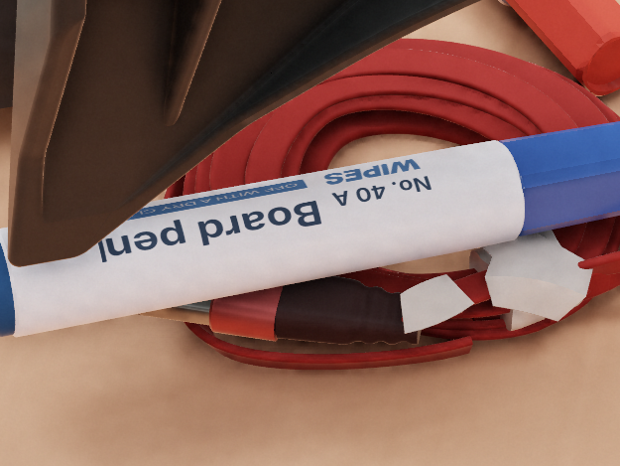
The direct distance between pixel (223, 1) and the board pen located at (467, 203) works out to 8.2 cm.
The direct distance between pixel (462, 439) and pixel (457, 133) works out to 7.6 cm.
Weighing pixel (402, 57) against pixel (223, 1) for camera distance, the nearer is pixel (223, 1).
